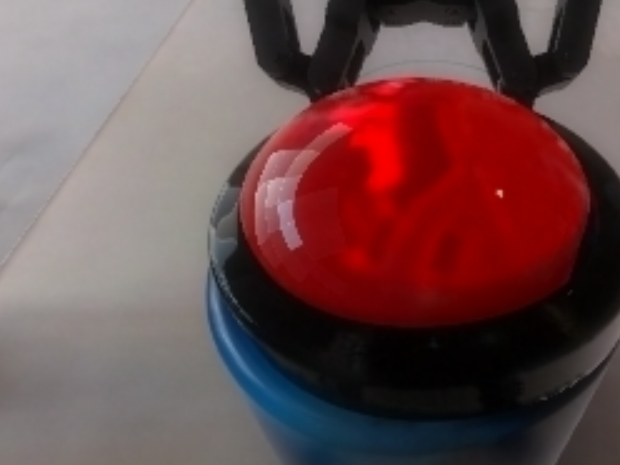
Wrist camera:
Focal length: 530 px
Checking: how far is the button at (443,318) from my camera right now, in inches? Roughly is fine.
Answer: 4 inches.
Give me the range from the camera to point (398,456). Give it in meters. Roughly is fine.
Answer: 0.10 meters.
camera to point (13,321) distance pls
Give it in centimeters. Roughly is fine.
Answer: 26 centimeters.
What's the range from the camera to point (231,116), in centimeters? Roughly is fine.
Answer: 36 centimeters.
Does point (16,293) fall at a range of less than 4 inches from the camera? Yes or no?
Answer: No.
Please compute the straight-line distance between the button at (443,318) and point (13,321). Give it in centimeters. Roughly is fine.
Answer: 22 centimeters.
